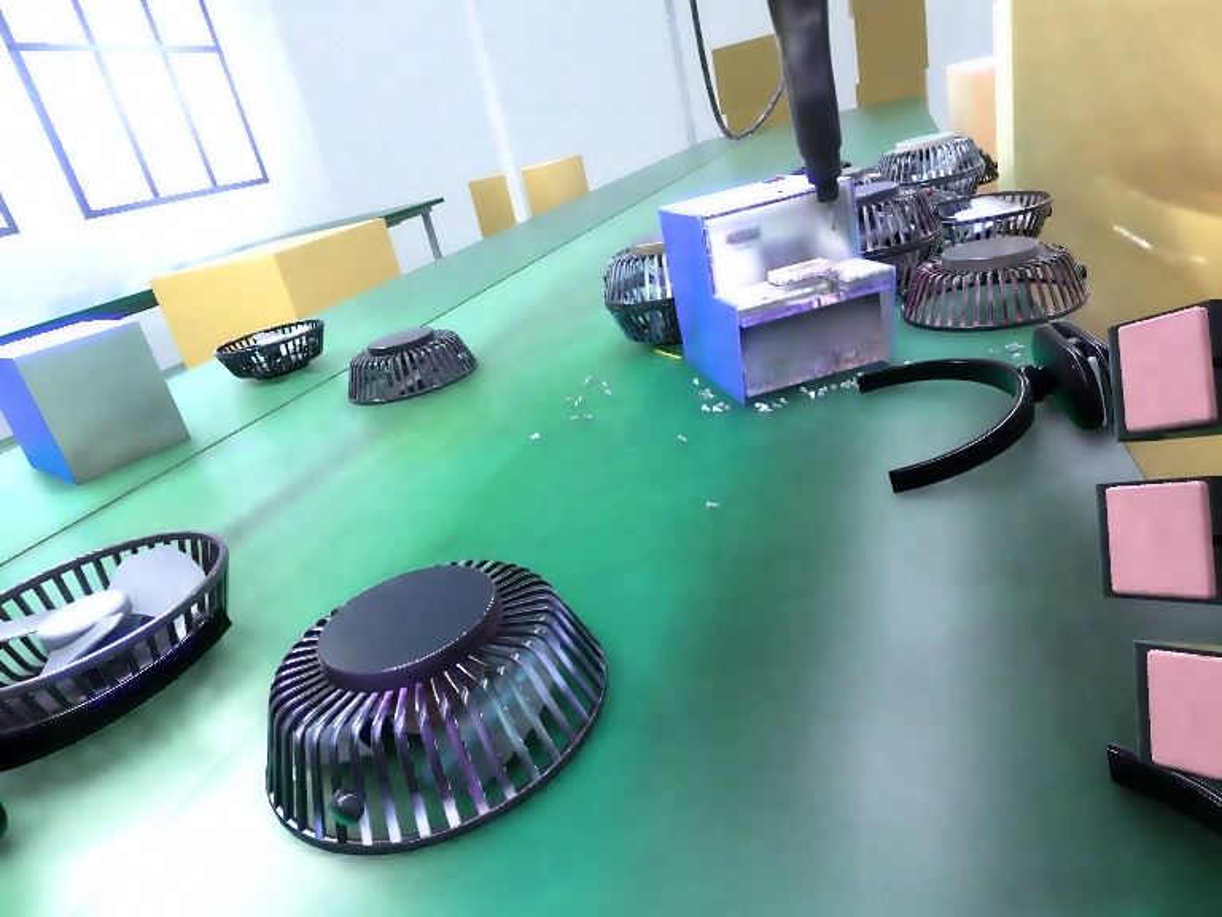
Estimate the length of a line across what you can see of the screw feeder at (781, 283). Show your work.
True size ~ 16.7 cm
Opposite edges: (678, 311), (868, 260)
Size in pixels = sqrt((868 - 678)**2 + (311 - 260)**2) = 197 px
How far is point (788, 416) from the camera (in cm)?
55.9
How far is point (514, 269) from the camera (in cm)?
150.7
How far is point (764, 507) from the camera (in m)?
0.45
